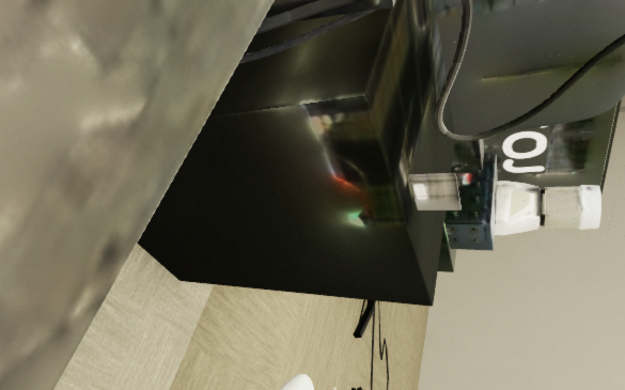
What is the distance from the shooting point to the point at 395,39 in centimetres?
48.9

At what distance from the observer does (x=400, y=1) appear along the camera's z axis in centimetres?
50.6

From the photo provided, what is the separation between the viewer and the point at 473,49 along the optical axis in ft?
3.565

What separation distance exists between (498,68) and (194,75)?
108.0 centimetres

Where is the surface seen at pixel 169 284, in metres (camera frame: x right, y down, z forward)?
(-0.301, 0.189, 0.880)

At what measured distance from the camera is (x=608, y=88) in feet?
3.576

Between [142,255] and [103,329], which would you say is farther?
[142,255]

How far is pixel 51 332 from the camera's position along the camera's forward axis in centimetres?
11.7

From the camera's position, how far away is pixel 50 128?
0.395ft

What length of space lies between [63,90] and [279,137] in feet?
1.138

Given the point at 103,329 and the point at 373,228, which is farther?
the point at 103,329

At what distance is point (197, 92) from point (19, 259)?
0.095 meters

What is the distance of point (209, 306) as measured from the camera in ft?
3.275

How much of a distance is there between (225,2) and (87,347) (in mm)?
699

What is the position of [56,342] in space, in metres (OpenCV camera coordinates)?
(-0.074, 0.043, 0.118)

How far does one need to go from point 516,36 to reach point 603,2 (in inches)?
6.22

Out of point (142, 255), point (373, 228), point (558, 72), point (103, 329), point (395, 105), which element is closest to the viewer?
point (395, 105)

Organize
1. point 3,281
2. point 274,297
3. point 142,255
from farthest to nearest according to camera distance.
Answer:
point 274,297 → point 142,255 → point 3,281

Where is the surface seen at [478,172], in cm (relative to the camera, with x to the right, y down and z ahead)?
(51.7, -6.4, 143.6)

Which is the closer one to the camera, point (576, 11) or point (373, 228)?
point (373, 228)

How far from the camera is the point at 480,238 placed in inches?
53.93

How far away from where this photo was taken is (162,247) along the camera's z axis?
30.92 inches

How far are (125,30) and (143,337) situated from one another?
2.596ft
